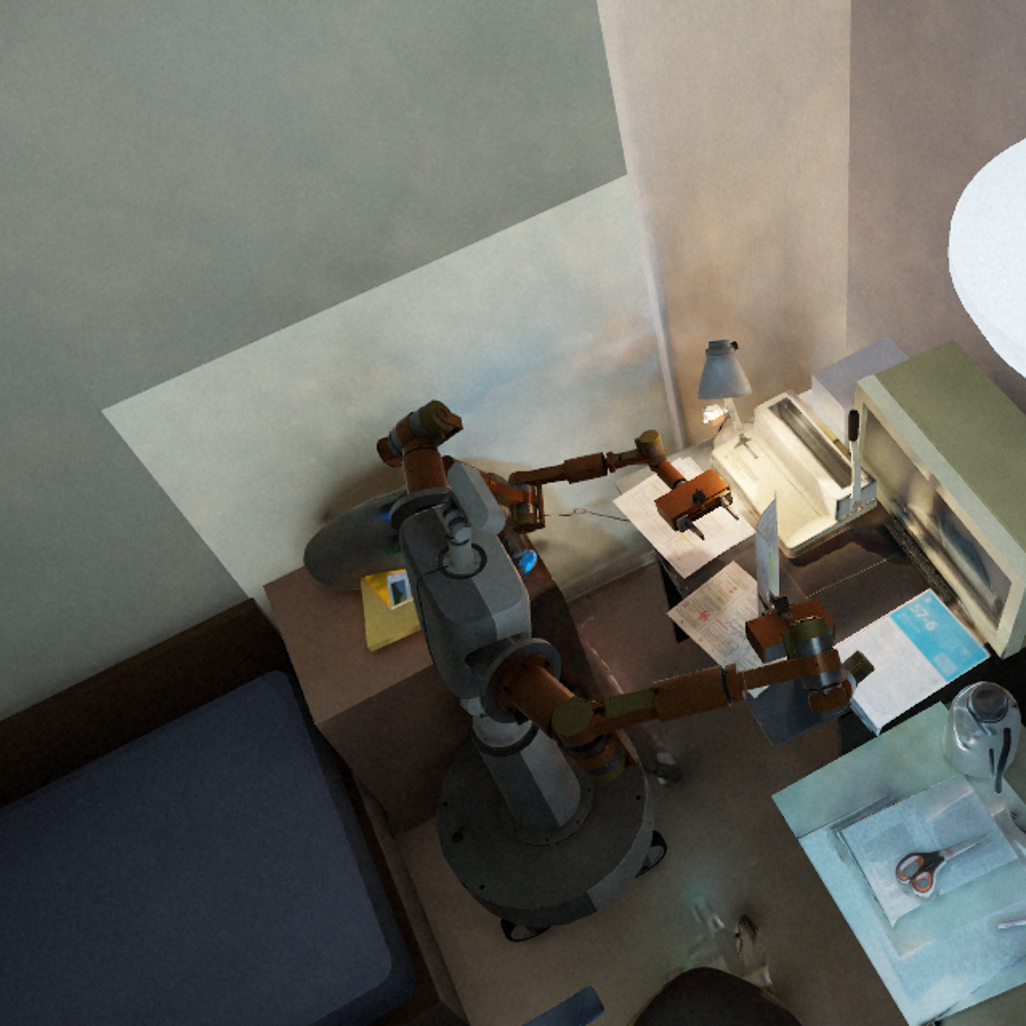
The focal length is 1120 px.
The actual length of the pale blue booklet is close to 0.30 m.
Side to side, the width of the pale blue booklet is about 0.21 m.
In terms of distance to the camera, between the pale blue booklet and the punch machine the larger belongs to the punch machine.
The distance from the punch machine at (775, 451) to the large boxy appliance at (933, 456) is 0.48 m.
